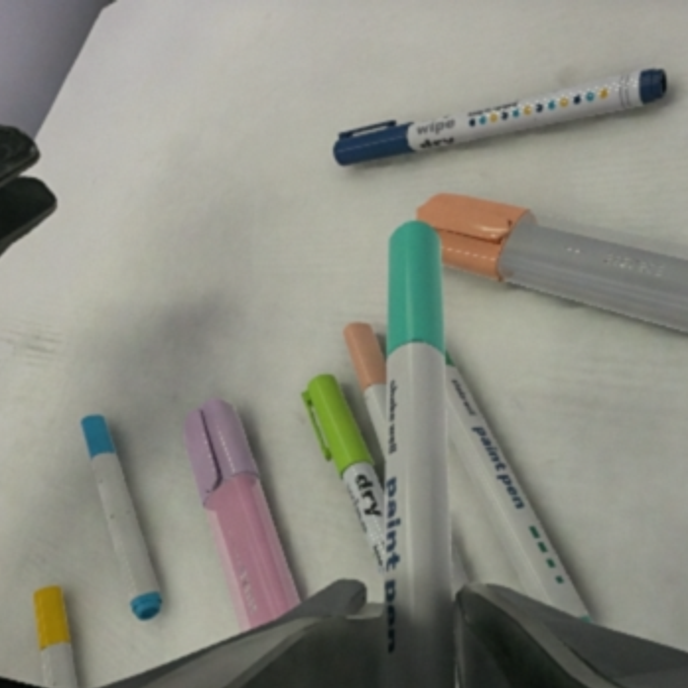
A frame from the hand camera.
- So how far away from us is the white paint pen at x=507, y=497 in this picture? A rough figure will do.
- 7 inches
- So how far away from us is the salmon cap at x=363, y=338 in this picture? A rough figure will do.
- 9 inches
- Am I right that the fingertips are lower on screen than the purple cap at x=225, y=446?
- yes
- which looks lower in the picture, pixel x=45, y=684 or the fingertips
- pixel x=45, y=684
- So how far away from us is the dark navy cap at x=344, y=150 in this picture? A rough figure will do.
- 11 inches
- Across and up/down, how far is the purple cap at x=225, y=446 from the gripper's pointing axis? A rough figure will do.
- left: 3 inches, down: 3 inches
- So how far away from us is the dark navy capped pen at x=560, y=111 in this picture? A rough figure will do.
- 9 inches
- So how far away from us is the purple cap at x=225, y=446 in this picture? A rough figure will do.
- 10 inches
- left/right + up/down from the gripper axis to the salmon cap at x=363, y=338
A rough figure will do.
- left: 1 inch, down: 1 inch
